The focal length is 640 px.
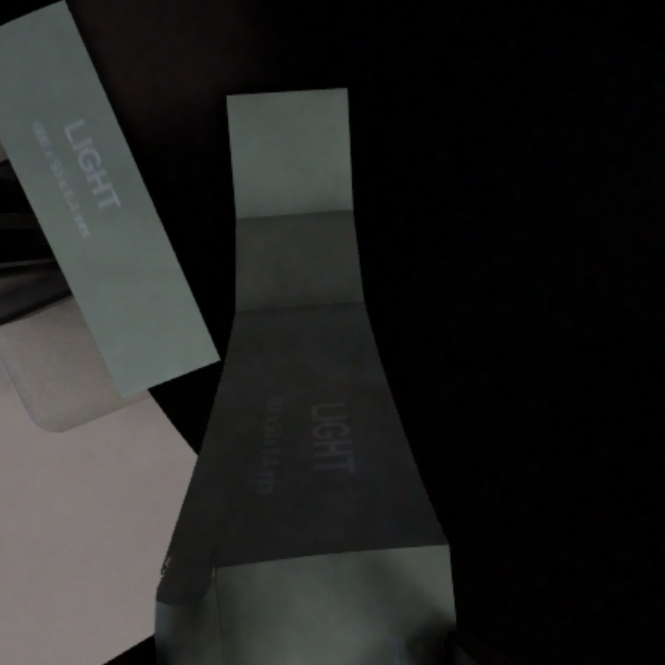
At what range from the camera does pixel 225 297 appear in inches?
11.35

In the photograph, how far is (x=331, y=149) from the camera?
0.276 metres

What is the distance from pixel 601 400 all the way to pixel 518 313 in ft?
0.186

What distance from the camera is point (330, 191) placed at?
0.913ft

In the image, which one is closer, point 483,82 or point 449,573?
point 449,573

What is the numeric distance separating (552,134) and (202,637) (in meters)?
0.250

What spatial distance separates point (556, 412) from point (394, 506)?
7.70 inches

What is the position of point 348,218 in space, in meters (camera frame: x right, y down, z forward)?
(0.006, -0.048, 0.277)

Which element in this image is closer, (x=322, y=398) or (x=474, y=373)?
(x=322, y=398)

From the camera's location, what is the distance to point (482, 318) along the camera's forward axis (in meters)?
0.291

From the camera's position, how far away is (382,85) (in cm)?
27.6

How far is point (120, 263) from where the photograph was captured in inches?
11.14

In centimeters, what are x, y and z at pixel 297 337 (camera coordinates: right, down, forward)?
(-1.2, 0.2, 22.4)

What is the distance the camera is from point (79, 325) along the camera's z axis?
80.6 cm

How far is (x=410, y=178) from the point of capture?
0.924ft

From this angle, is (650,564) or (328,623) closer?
(328,623)

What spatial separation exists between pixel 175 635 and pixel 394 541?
4.1 cm
